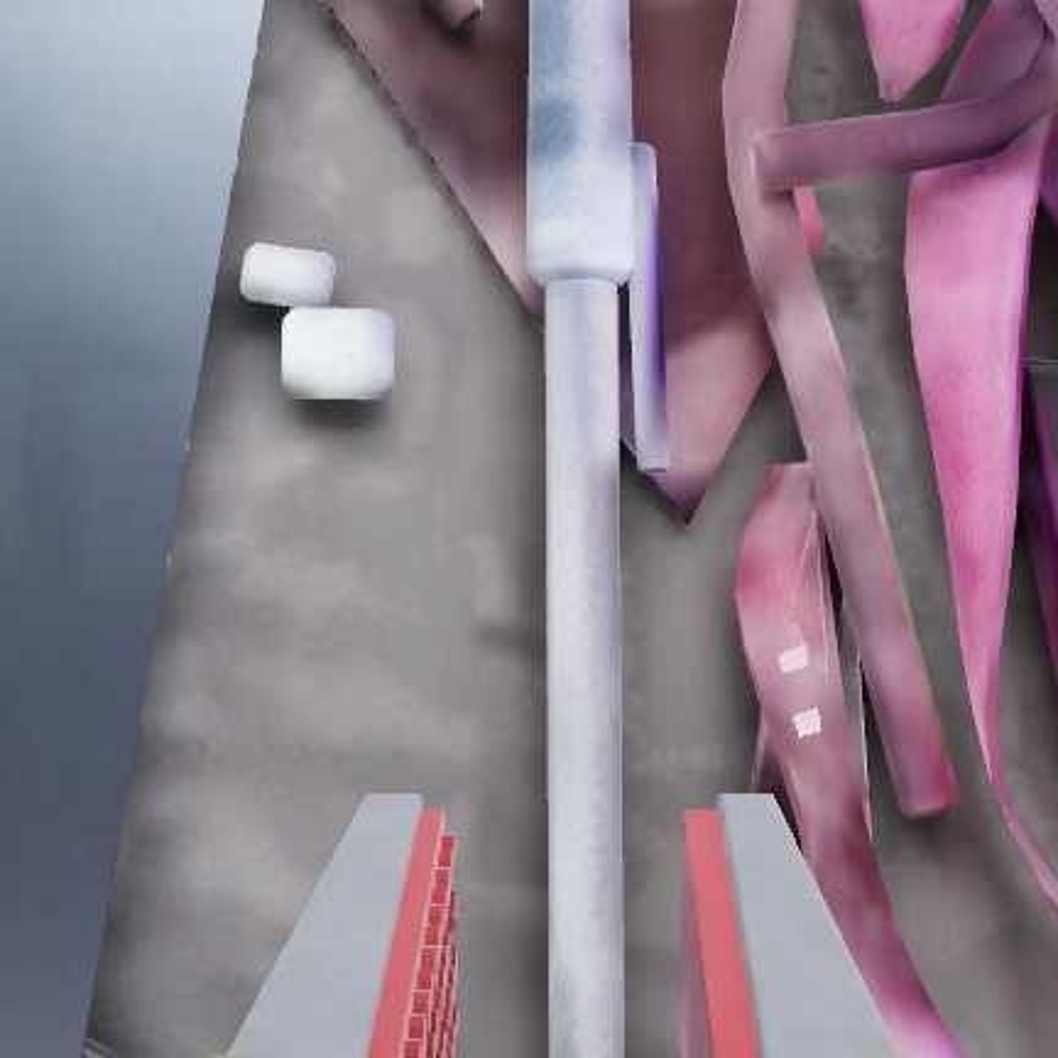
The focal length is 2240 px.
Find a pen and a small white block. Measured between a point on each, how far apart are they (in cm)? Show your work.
Pen: pixel (596, 860), depth ≈ 21.0 cm
Small white block: pixel (324, 358), depth ≈ 21.6 cm
Gap across the image ≈ 5.4 cm
Depth gap = 21.6 - 21.0 = 0.6 cm
Straight-line distance = √(gap across the image² + depth gap²) = √(5.4² + 0.6²) = 5.4 cm
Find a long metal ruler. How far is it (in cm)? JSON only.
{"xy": [69, 214], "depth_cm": 21.4}
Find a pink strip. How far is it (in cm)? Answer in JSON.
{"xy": [973, 331], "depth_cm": 21.8}
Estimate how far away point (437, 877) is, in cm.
17.8
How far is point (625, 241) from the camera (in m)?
0.216
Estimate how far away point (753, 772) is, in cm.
21.9
